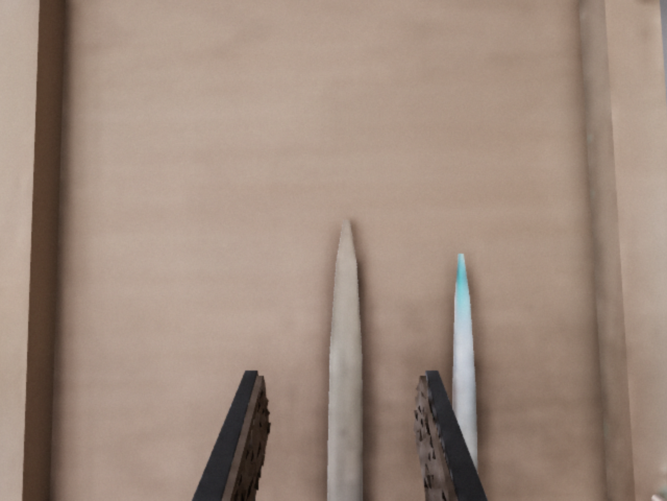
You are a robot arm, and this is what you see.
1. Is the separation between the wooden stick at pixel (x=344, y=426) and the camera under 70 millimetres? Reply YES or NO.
NO
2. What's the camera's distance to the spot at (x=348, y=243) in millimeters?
178
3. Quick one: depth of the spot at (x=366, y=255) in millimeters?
182
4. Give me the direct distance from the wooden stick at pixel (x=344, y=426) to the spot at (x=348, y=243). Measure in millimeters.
77
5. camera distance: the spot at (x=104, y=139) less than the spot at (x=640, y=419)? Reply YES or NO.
NO
